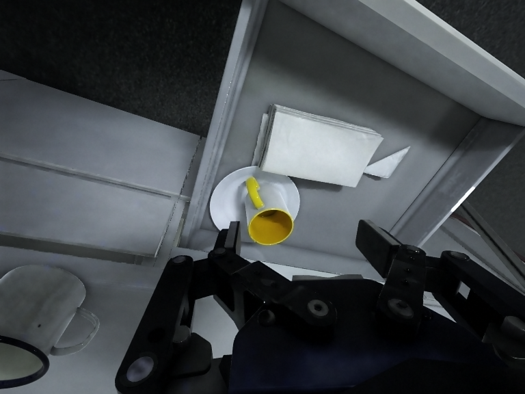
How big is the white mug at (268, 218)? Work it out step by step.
Real size ≈ 12.1 cm
Edge pixels: (265, 184), (272, 244)
Size in the image = √((272 - 265)² + (244 - 184)²) = 60 px
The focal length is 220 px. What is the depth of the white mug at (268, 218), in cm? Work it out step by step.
Distance = focal length × real size / size in the image = 220 × 12.1 / 60 = 44.4 cm
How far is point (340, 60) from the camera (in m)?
0.354
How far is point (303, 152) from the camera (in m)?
0.372
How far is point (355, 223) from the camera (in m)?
0.544
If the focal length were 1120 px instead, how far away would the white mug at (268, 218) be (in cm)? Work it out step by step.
Distance = focal length × real size / size in the image = 1120 × 12.1 / 60 = 225.9 cm
